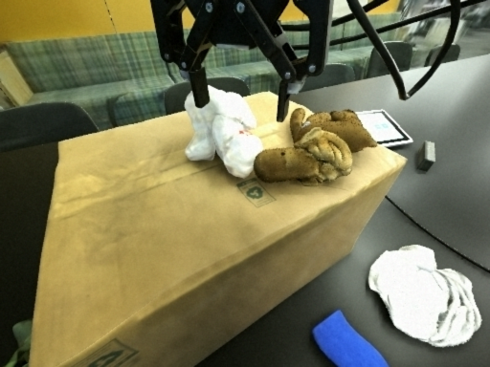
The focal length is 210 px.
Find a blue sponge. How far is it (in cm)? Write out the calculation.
Pixel: (332, 332)
Endpoints: (333, 363), (361, 337)
Size in pixels = √((361 - 333)² + (363 - 337)²) = 38 px
True size ≈ 6.5 cm
Depth = focal length · true size / size in pixels = 210 · 6.5 / 38 = 35.9 cm
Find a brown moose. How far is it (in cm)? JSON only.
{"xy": [319, 140], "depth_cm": 25.3}
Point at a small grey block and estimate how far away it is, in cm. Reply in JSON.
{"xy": [426, 159], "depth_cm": 67.4}
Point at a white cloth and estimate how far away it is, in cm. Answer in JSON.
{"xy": [412, 292], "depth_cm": 38.6}
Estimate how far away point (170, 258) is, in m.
0.197
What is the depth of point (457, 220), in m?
0.551
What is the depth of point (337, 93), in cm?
123.0
